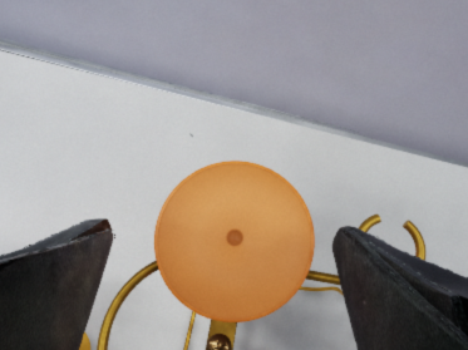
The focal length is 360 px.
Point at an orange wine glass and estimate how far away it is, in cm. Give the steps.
Pixel: (234, 231)
Edge pixels: (177, 298), (291, 184)
Size in pixels = sqrt((291 - 177)^2 + (298 - 184)^2) = 161 px
Physical size ≈ 7.5 cm
Distance from the camera = focal length * physical size / size in pixels = 360 * 7.5 / 161 = 16.8 cm
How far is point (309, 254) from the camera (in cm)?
16.8
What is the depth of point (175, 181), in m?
0.55
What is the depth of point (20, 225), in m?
0.52
